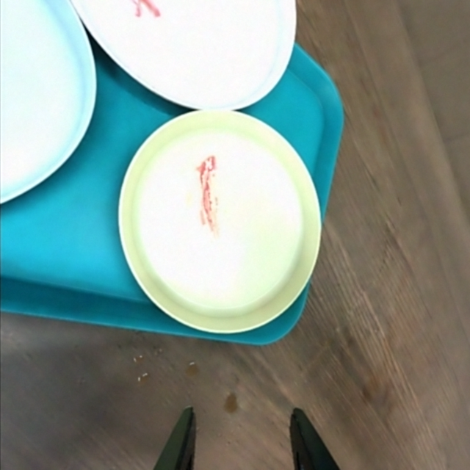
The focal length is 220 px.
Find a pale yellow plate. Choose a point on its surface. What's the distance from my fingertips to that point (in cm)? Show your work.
Where the fingertips would meet: at (243, 417), depth ≈ 9.5 cm
Pale yellow plate: at (219, 179), depth ≈ 19.4 cm
Ahead = object depth - fingertip depth = 19.4 - 9.5 = 9.9 cm
Right of the fingertips ≈ -1.8 cm
Down from the fingertips ≈ -13.0 cm
Distance = √(ahead² + right² + down²) = √(9.9² + (-1.8)² + (-13.0)²) = 16.4 cm
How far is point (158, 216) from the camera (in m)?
0.170
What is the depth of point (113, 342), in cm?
16.0
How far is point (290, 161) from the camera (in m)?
0.219
